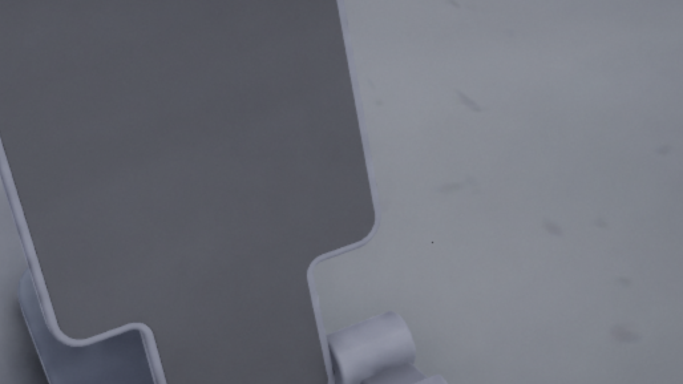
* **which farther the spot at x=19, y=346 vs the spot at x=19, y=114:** The spot at x=19, y=346
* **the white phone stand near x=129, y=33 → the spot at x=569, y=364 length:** 14.5 cm
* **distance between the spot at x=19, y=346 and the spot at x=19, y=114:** 10.8 cm
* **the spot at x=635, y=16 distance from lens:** 35.9 cm
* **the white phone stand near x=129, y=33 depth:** 17.6 cm
